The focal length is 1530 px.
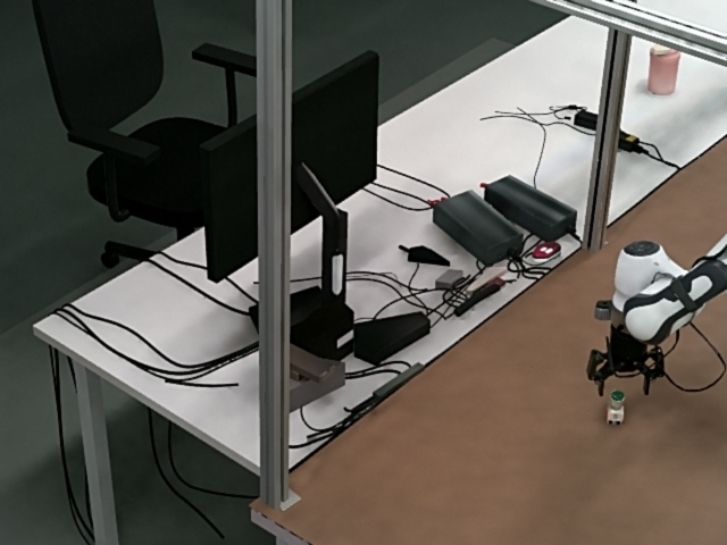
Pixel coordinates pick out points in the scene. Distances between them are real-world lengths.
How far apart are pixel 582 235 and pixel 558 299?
0.284 meters

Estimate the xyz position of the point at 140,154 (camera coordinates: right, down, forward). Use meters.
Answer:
(-0.592, -0.312, 4.047)

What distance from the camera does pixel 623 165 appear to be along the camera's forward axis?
3.989m

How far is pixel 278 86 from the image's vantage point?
238.3 centimetres

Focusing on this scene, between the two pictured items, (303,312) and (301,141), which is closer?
(301,141)

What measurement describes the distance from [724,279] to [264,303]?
0.806 meters

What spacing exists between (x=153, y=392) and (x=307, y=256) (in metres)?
0.599

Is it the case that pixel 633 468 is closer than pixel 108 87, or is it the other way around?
pixel 633 468

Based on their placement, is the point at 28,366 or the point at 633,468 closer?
the point at 633,468

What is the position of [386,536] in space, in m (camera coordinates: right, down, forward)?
(0.043, 0.493, 2.852)

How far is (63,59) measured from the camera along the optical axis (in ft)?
13.790

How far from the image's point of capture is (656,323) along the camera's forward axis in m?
2.784

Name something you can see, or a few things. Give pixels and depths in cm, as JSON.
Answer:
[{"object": "small black wedge", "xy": [415, 254], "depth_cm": 360.6}, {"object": "green button switch", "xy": [615, 413], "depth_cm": 310.2}, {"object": "power supply", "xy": [512, 198], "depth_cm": 373.8}, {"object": "pink container", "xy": [657, 67], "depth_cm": 427.1}, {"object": "black wedge-shaped box", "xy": [382, 334], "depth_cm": 331.0}]

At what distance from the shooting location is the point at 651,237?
3702mm

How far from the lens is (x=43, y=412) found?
4.248 m

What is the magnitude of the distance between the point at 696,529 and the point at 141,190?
203.6 cm

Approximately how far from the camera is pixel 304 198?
10.358 feet

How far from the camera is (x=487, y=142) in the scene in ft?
13.382
